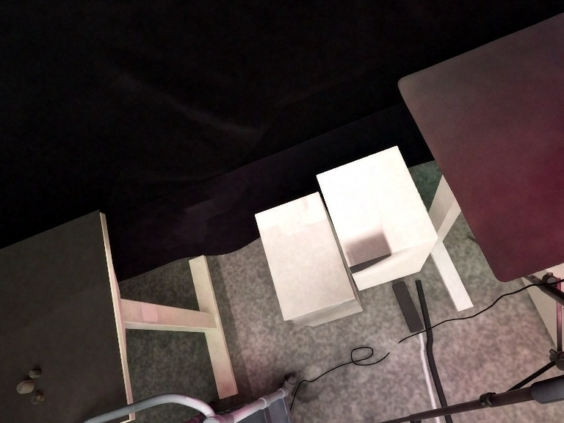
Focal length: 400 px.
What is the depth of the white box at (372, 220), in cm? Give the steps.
Real span: about 27.2 cm
Opposite edges: (337, 234), (422, 202)
Span in pixels = sqrt((422 - 337)^2 + (234 - 202)^2) = 91 px
Depth = focal length * real span / span in pixels = 400 * 27.2 / 91 = 119.6 cm
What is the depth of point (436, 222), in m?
1.440
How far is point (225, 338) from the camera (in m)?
1.823
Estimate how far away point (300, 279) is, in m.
1.255
